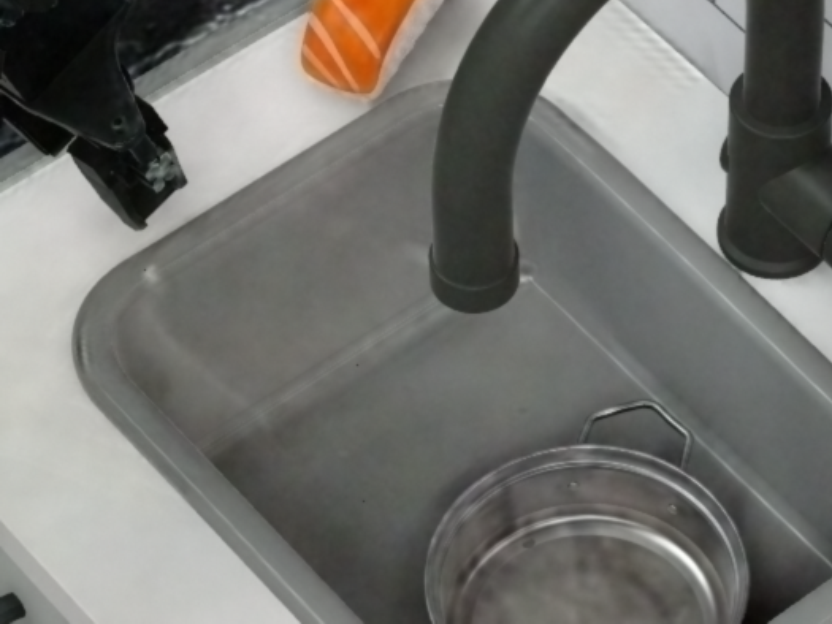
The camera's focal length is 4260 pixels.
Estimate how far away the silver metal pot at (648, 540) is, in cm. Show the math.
Physical span ≈ 8.7 cm
Opposite edges: (446, 511), (727, 511)
Span in pixels = 727 − 446 = 281 px
Depth = focal length × physical span / span in pixels = 4260 × 8.7 / 281 = 131.9 cm
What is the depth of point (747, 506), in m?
1.36
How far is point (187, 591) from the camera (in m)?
1.26
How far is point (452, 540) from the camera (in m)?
1.32
